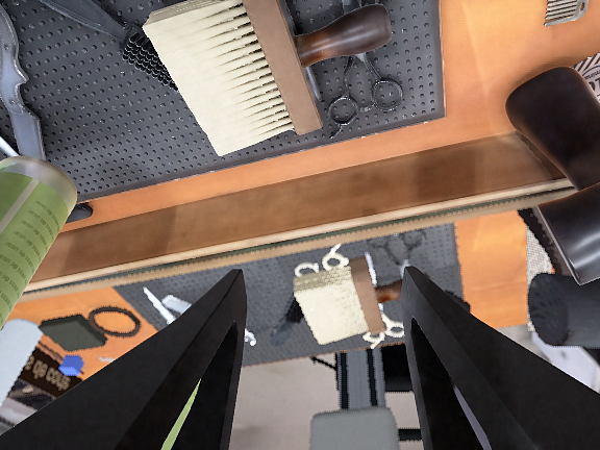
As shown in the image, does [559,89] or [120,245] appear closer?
[559,89]

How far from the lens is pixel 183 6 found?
0.27 m

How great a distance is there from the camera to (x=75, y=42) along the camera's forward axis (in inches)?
12.54

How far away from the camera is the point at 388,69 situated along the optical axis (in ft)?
1.05

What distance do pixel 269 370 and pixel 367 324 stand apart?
7.5 centimetres

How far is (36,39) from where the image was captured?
0.32m

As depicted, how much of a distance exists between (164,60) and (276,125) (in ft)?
0.28

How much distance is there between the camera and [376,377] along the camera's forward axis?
0.26 meters

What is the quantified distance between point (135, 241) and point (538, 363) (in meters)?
0.41

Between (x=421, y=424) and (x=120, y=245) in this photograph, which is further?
(x=120, y=245)

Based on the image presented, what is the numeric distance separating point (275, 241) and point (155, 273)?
121 millimetres

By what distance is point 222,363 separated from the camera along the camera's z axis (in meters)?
0.11

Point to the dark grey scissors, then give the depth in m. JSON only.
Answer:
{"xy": [371, 70], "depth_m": 0.314}

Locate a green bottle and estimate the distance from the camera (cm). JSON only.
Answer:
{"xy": [22, 232], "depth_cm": 26.3}

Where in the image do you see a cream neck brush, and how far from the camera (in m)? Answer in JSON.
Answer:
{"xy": [204, 46], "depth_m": 0.269}

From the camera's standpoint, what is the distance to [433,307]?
0.09 metres

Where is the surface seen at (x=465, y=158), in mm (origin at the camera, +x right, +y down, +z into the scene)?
(147, -59, 355)

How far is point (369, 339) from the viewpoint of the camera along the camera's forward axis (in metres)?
0.28

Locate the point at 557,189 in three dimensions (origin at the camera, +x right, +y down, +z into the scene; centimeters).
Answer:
(20.8, -2.9, 31.7)

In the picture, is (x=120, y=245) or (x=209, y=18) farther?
(x=120, y=245)
